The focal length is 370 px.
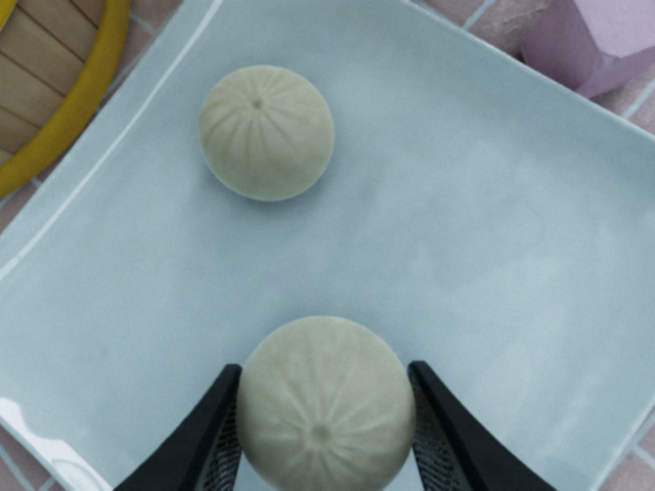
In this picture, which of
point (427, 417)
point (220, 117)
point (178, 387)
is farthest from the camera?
point (178, 387)

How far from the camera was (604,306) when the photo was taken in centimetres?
13.9

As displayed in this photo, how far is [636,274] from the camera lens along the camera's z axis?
5.39 inches

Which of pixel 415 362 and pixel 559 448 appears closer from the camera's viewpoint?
pixel 415 362

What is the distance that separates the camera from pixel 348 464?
85 mm

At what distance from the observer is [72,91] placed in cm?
17.1

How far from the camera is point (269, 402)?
9.0cm

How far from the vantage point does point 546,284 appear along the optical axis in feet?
0.477

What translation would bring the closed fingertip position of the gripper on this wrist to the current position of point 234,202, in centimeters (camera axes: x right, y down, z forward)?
(-4.1, -6.4, 4.7)

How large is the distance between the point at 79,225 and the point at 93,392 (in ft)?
0.243

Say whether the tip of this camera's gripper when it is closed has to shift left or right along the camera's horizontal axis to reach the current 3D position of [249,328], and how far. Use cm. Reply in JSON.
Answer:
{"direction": "left", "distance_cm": 3.3}

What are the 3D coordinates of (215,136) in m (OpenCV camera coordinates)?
(-0.040, -0.039, 0.129)

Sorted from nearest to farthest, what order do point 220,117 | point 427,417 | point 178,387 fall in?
point 427,417, point 220,117, point 178,387

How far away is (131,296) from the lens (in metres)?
0.161

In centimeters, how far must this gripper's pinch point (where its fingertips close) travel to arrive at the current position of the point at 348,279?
4.8

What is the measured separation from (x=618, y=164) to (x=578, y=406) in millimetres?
90

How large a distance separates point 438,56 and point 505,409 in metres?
0.144

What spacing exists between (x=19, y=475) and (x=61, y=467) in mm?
44

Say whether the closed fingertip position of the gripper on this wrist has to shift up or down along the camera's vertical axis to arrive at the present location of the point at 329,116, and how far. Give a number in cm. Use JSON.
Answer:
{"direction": "up", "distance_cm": 9.3}

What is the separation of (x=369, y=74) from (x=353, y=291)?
0.317 ft

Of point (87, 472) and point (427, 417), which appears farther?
point (87, 472)

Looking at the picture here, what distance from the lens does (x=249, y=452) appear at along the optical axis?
95mm

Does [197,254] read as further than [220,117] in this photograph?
Yes

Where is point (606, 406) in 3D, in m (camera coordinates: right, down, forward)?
(0.097, 0.056, 0.131)

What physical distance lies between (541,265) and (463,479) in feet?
0.327

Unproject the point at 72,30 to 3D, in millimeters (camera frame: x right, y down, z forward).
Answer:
(-115, -97, 162)

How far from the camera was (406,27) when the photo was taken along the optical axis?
0.157m
